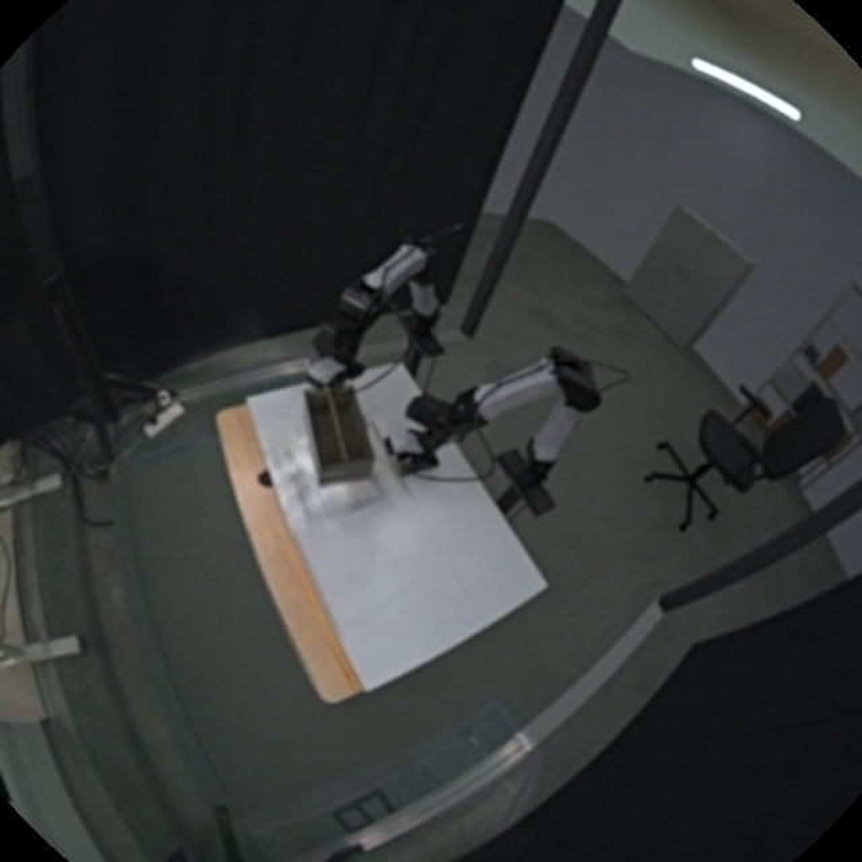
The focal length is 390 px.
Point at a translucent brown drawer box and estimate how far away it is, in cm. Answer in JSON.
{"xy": [336, 457], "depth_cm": 84.9}
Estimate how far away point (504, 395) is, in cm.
76.5
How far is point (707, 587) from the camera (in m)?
1.28
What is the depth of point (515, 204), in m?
1.66
